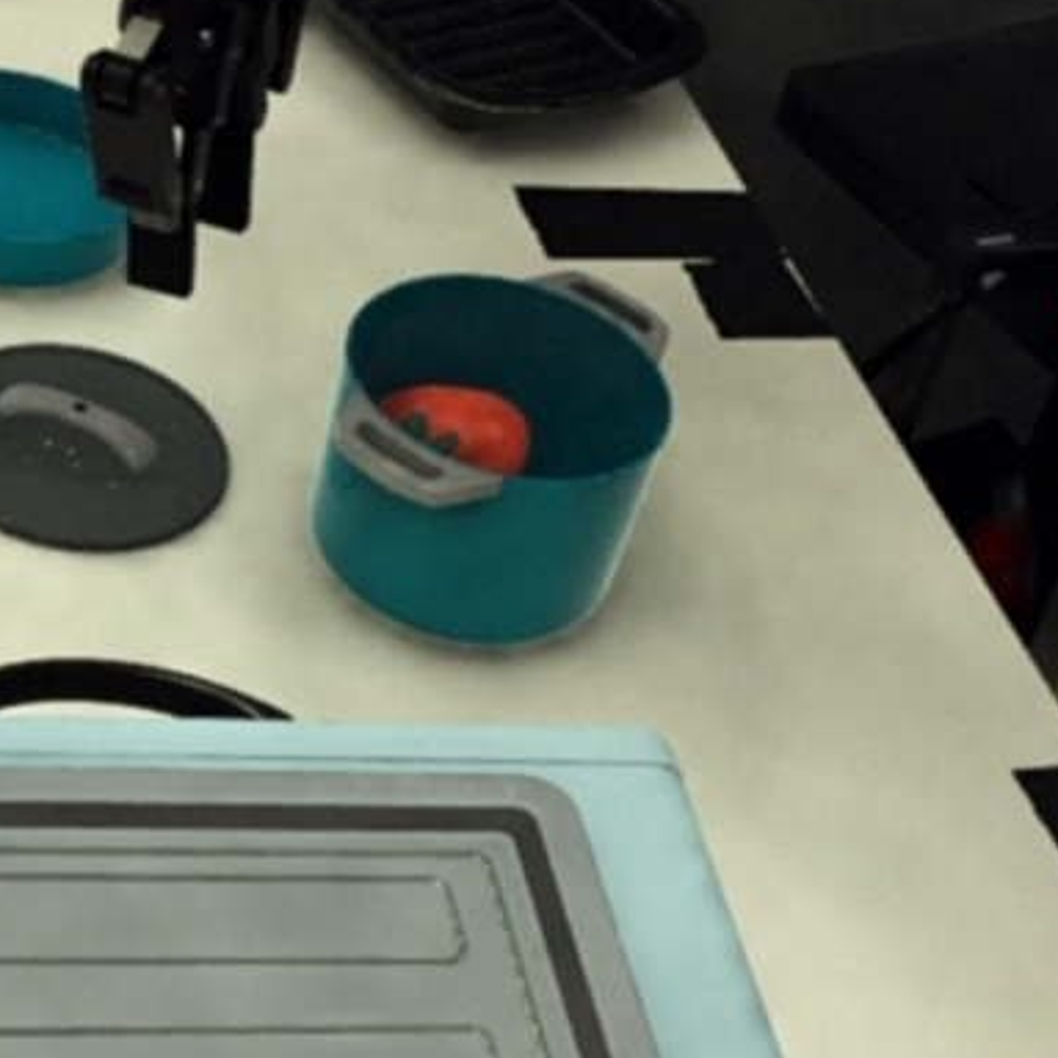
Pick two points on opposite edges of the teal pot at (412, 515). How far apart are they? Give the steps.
Real span ≈ 10.9 cm
Opposite edges: (328, 415), (646, 486)
Span in pixels = √((646 - 328)² + (486 - 415)²) = 326 px
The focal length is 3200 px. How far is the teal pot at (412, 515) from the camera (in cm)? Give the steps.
Distance from the camera = focal length × real span / span in pixels = 3200 × 10.9 / 326 = 107.0 cm
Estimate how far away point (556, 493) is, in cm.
103.9
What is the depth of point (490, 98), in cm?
130.5
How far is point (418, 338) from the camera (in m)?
1.123
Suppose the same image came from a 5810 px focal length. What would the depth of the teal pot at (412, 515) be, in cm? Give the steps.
Distance from the camera = focal length × real span / span in pixels = 5810 × 10.9 / 326 = 194.3 cm
